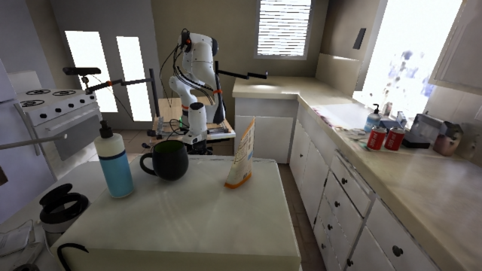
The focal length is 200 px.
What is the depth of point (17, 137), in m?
1.422
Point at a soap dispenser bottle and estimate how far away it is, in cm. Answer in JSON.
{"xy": [371, 118], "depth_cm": 124.5}
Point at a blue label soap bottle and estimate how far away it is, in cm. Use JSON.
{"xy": [117, 167], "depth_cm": 51.6}
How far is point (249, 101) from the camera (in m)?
2.249
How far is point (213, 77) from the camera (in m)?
1.038
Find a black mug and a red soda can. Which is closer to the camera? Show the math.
Black mug: at (166, 156), depth ≈ 56.8 cm
Red soda can: at (395, 144), depth ≈ 104.8 cm
Comparison: 56.8 < 104.8
Closer to the camera: black mug
